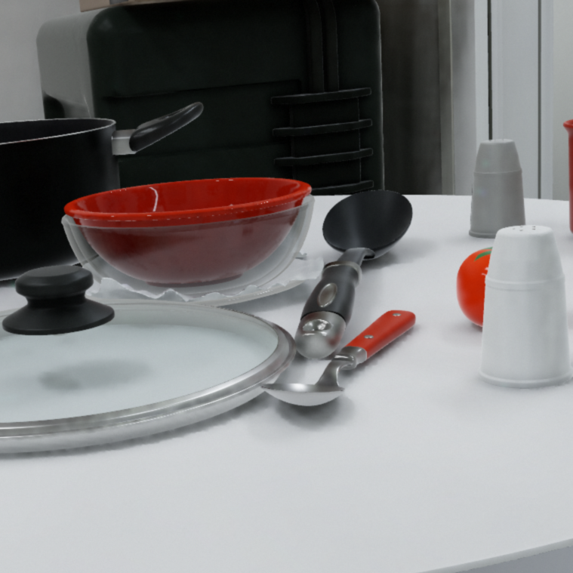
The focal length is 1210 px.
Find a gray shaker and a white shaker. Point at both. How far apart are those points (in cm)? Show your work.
Gray shaker: at (497, 160), depth ≈ 91.6 cm
White shaker: at (536, 319), depth ≈ 56.1 cm
Gap across the image ≈ 15.8 cm
Depth gap = 91.6 - 56.1 = 35.5 cm
Straight-line distance = sqrt(gap across the image^2 + depth gap^2) = sqrt(15.8^2 + 35.5^2) = 38.9 cm
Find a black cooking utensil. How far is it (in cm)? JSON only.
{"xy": [367, 215], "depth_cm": 93.3}
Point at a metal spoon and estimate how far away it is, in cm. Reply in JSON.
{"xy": [372, 340], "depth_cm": 63.7}
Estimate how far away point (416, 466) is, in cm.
48.4
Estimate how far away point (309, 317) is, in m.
0.663
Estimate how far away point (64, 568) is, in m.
0.419
